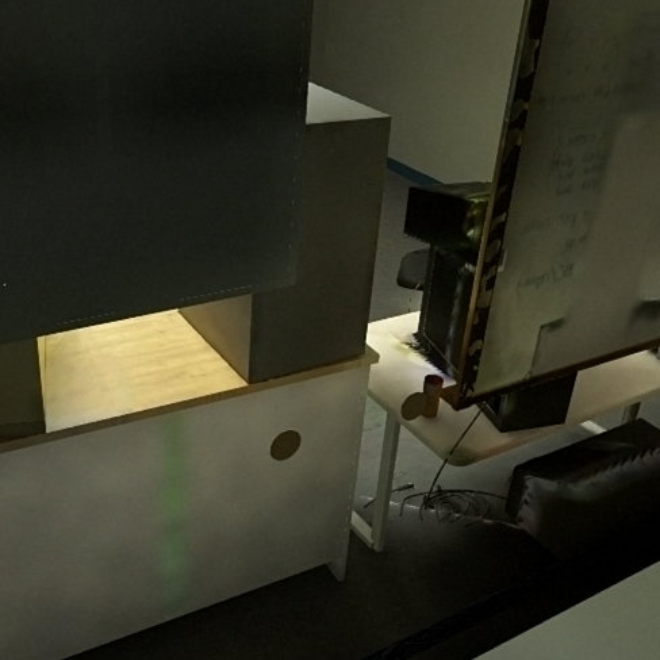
> depth from camera for the spot at pixel x=107, y=371
1) 1.05 metres 2) 2.17 metres 3) 1.51 metres
2
> Along the viewing direction, how far away is the spot at pixel x=355, y=319?
1) 18.54 metres 2) 2.28 metres 3) 4.59 metres 4) 9.23 metres
2
> If I'm looking through this camera, how far away is the spot at pixel x=111, y=10?
1) 1.23 metres 2) 0.38 metres 3) 0.68 metres
1
> distance camera the spot at pixel x=18, y=514
1) 2.01 metres 2) 3.02 metres 3) 4.55 metres 4) 1.33 metres
1
> Determine whether the spot at pixel x=130, y=583 or the spot at pixel x=103, y=52 is closer to the camera.
1) the spot at pixel x=103, y=52 2) the spot at pixel x=130, y=583
1
